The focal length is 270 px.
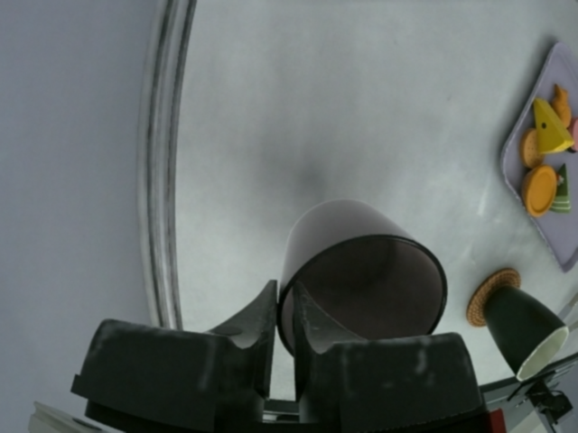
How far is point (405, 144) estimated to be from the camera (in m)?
0.226

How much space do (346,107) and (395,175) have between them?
0.077 meters

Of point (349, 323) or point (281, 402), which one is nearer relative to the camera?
point (349, 323)

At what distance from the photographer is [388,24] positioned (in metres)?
0.186

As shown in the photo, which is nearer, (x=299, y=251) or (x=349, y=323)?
(x=299, y=251)

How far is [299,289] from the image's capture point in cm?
12.7

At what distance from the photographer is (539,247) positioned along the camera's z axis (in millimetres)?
268

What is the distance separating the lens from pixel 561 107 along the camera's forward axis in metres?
0.183

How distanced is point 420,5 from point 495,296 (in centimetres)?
34.3

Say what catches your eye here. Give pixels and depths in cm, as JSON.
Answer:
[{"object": "orange round disc", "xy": [540, 194], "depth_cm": 21.6}, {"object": "green striped pastry", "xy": [559, 203], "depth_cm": 21.4}, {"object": "small tan pastry", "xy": [527, 139], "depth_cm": 20.5}]

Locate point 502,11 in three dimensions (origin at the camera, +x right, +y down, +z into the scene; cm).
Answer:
(23.3, -22.4, 16.6)

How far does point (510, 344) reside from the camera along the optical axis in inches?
8.13

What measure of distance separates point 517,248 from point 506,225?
53mm

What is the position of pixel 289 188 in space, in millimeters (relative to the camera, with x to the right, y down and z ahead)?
(0, -25, 241)

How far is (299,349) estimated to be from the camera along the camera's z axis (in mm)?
79

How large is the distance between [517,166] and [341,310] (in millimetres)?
258

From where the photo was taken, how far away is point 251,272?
10.71 inches
